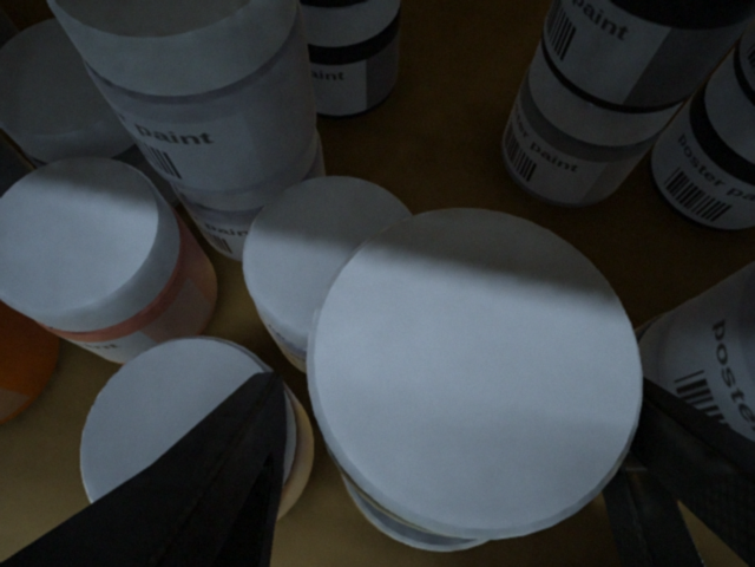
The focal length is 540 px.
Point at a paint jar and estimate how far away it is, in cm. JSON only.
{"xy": [542, 168], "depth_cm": 18.3}
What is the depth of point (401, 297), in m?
0.075
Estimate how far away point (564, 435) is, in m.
0.068
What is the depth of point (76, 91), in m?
0.152
